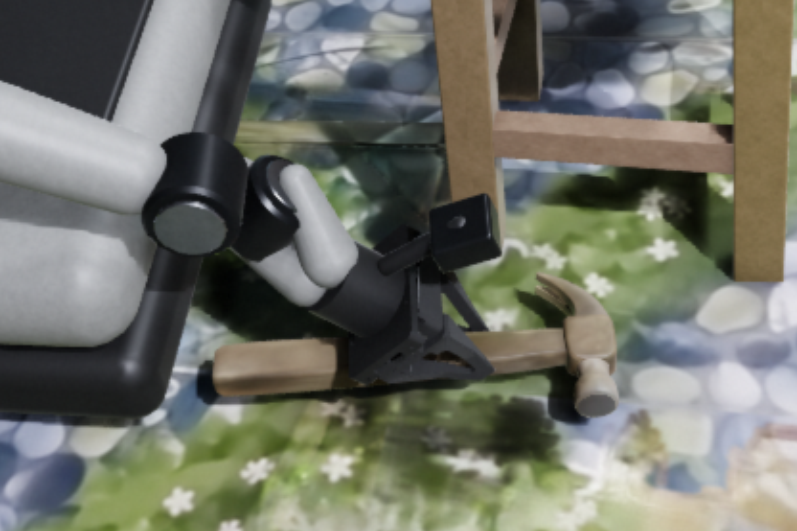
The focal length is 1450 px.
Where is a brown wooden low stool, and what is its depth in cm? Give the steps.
Pixel: (487, 23)
Opposite edges: (441, 105), (790, 105)
Size in pixels = 790 - 441 = 349 px
Actual size ~ 23.5 cm
Distance = focal length * actual size / size in pixels = 1450 * 23.5 / 349 = 97.6 cm
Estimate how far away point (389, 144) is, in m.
1.26
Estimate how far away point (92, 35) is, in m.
1.12
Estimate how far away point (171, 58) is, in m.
1.11
